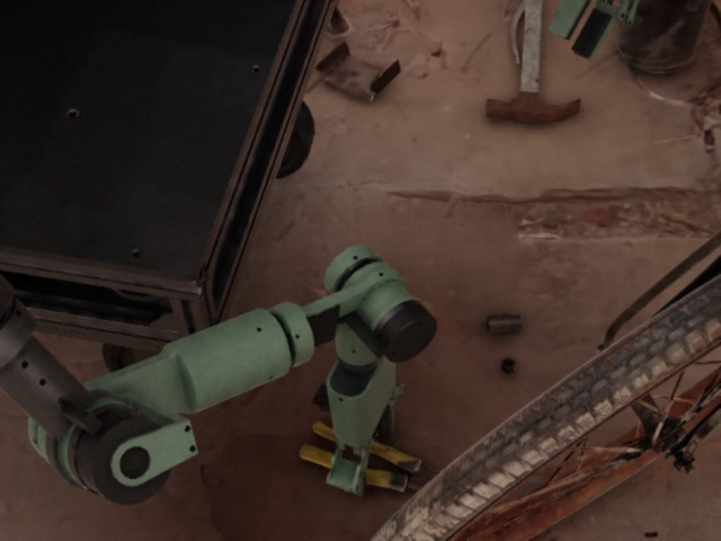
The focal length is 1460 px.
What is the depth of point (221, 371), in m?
1.207
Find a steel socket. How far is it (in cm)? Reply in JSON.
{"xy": [499, 321], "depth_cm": 169.7}
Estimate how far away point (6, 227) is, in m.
1.350
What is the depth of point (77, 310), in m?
1.408
